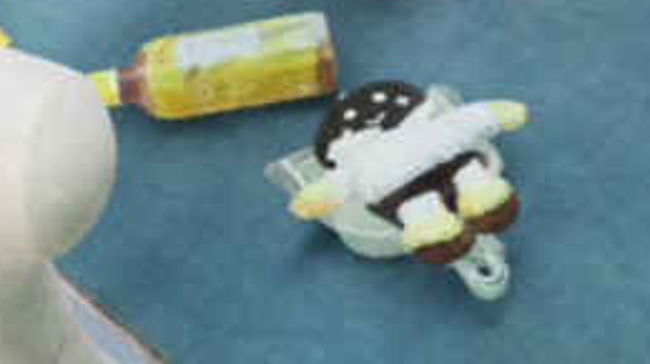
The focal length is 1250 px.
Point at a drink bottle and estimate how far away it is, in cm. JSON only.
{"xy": [194, 84], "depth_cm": 103.1}
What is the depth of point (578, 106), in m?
1.01
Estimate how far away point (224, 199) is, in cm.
101.0
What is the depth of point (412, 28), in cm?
110.0
